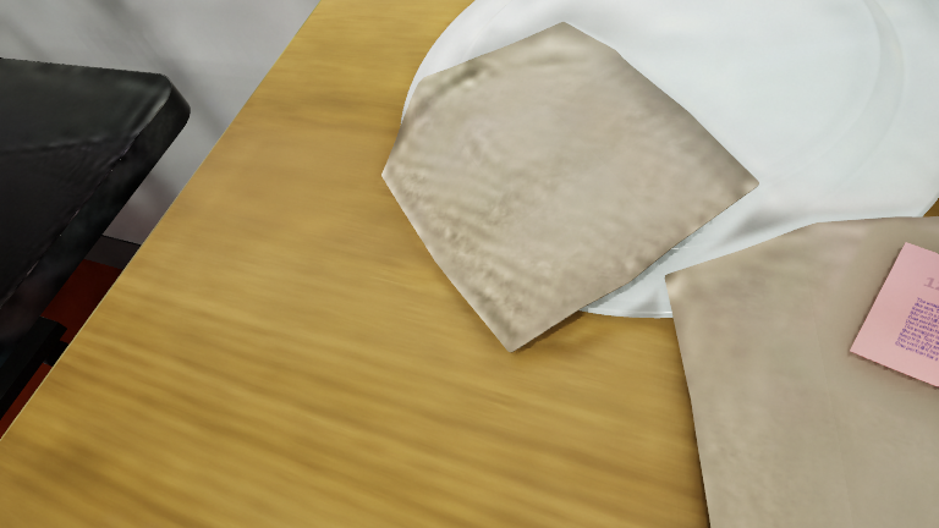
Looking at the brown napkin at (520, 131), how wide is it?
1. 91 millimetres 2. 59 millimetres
1.
